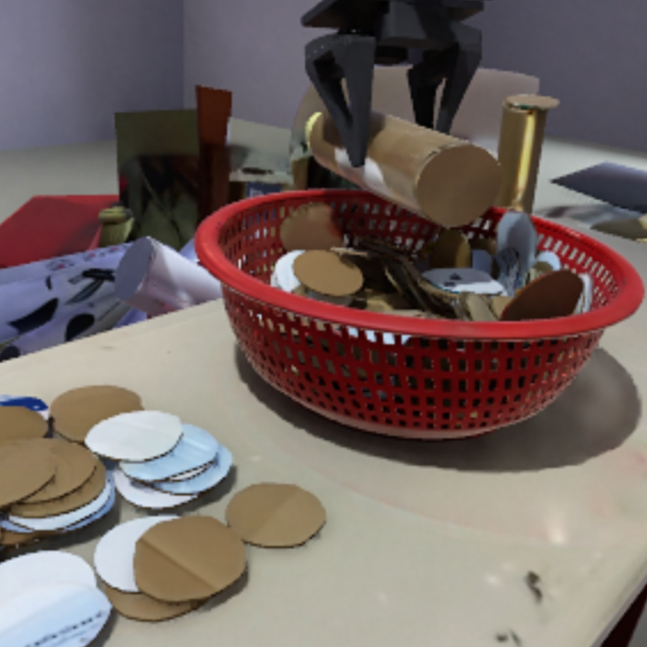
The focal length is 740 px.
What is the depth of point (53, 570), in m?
0.33
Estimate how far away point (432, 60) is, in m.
0.51
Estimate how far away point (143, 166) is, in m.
1.75
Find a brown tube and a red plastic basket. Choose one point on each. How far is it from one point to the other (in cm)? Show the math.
Brown tube: at (414, 180), depth ≈ 43.4 cm
Red plastic basket: at (223, 267), depth ≈ 42.4 cm
Difference across the image ≈ 12.2 cm
Depth difference = 43.4 − 42.4 = 1.0 cm
Total distance = √(difference across the image² + depth difference²) = √(12.2² + 1.0²) = 12.2 cm
